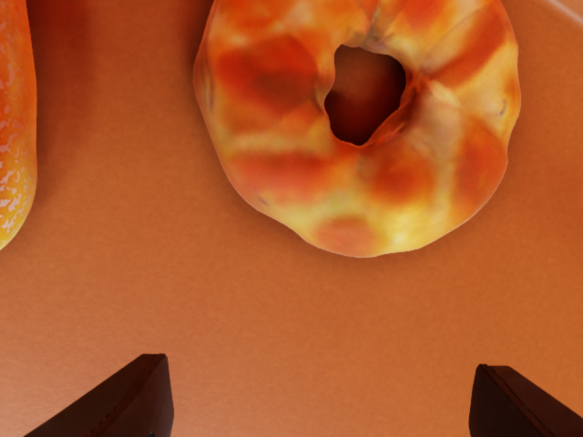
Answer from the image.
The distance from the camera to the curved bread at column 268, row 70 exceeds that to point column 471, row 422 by 61 mm.
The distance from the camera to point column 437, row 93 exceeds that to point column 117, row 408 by 101 mm.
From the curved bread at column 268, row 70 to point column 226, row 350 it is 90 mm.
